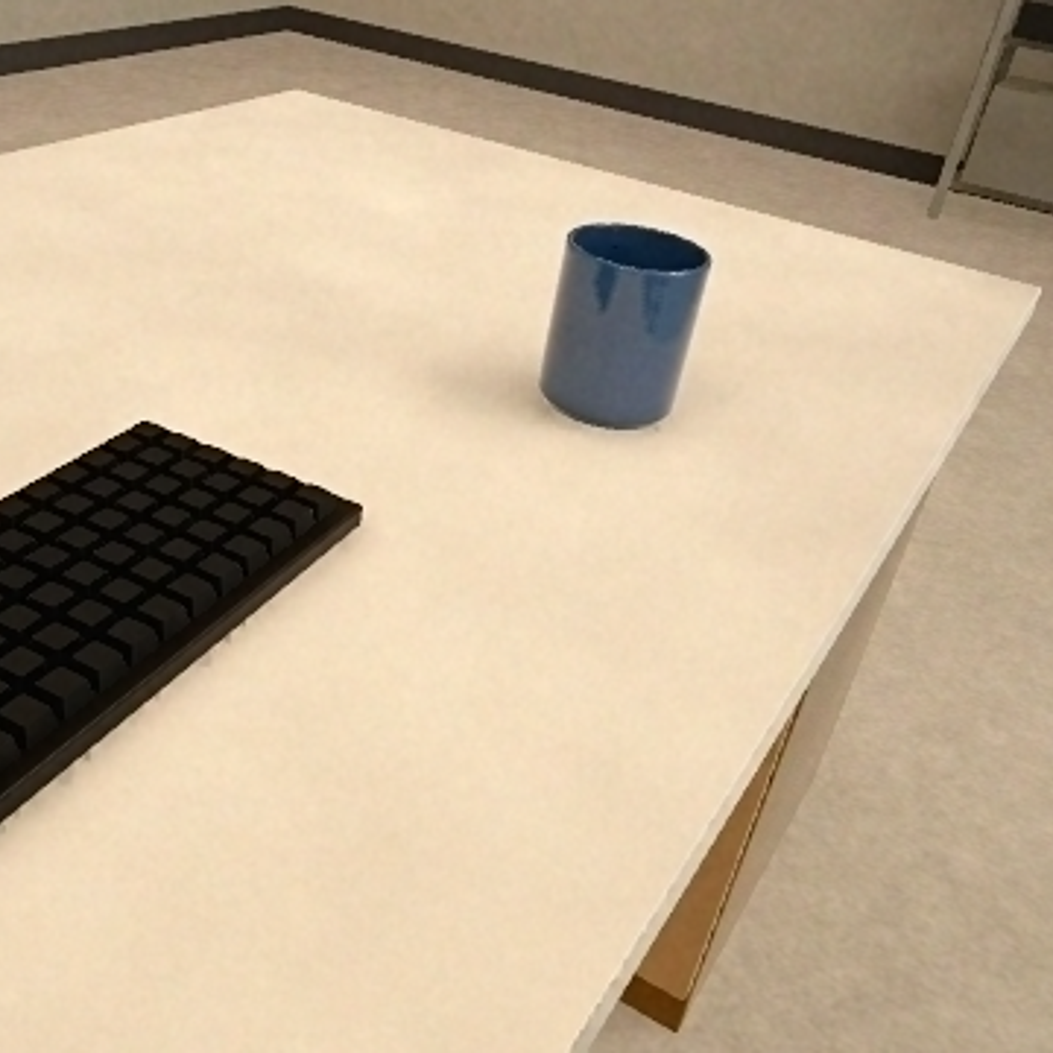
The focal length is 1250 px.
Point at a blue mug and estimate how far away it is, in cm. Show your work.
Location: (592, 364)
Edges: (595, 426), (645, 225)
Apparent size = sqrt((645 - 595)^2 + (426 - 225)^2) = 207 px
Actual size ≈ 12.2 cm
Distance = focal length * actual size / apparent size = 1250 * 12.2 / 207 = 73.7 cm
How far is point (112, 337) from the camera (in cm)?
74.3
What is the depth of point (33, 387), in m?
0.68
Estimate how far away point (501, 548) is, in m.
0.58
